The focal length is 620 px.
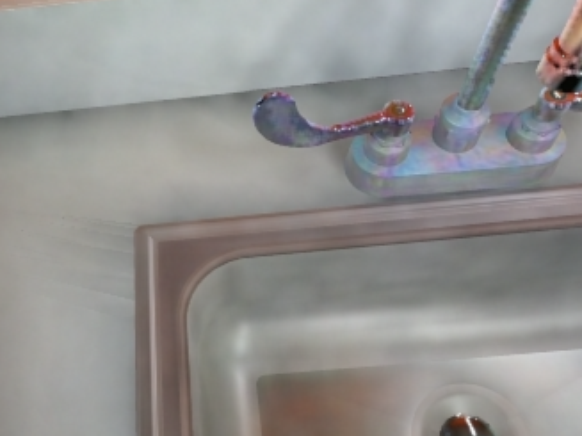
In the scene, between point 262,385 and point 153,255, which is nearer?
point 153,255

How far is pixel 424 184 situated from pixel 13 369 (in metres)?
0.317

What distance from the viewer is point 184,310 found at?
41.9 cm

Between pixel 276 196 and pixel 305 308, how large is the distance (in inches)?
4.12

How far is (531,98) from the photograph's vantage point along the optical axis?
1.761 feet

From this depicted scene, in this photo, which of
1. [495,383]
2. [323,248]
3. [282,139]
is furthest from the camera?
[495,383]

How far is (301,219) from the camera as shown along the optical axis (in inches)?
18.19

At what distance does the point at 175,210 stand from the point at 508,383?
0.995ft

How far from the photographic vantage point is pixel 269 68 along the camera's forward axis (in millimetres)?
516

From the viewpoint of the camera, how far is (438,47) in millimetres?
528

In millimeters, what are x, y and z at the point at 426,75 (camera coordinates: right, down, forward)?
(108, -115, 548)

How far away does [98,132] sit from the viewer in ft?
1.652

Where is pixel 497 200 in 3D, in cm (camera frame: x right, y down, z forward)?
(14.6, -1.1, 47.8)

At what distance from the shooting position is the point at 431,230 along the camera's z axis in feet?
1.518

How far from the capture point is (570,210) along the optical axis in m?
0.477

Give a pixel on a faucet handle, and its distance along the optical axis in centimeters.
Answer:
[273, 121], 39.9 centimeters

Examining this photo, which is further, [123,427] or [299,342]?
[299,342]

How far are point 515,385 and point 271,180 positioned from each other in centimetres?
25.9
